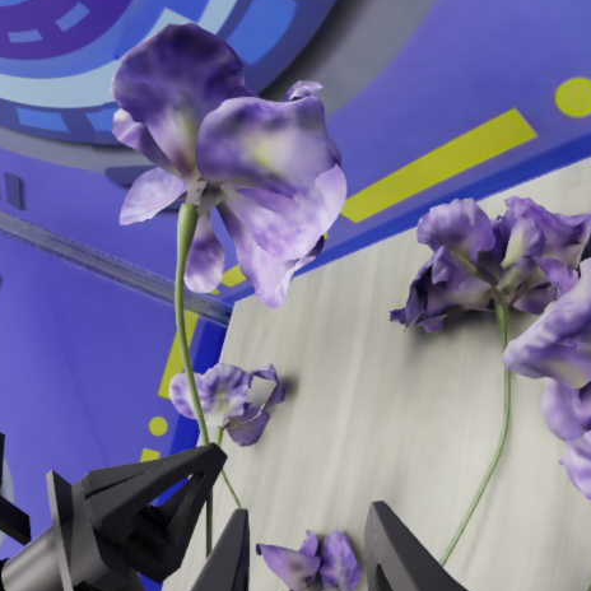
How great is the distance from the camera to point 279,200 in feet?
0.537

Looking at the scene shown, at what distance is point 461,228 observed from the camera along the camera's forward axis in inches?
11.00

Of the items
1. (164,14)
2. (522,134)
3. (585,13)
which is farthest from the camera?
(522,134)

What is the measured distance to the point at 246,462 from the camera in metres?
0.522

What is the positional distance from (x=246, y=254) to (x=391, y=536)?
0.150 m

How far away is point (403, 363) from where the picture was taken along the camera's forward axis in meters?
0.366

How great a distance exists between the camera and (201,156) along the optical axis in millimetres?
148

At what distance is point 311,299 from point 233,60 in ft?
1.334

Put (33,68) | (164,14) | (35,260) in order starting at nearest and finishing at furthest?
(164,14) → (33,68) → (35,260)

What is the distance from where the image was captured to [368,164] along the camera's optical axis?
14.15 inches

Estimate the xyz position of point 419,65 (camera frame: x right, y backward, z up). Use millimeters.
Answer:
(85, -249, 155)

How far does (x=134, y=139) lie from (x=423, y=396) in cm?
28.2

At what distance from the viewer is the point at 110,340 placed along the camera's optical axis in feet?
2.285

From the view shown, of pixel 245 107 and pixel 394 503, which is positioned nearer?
pixel 245 107

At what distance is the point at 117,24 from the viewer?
25.4 centimetres

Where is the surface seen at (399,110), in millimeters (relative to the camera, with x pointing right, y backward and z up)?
(79, -292, 139)

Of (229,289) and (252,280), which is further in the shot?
(229,289)

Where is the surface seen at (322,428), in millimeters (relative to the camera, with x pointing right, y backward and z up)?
(29, -423, -137)

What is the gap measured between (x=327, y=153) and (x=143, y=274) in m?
0.638

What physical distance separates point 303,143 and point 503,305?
20.3 centimetres

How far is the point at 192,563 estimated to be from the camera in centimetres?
53.0

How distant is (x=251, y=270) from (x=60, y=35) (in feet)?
0.887
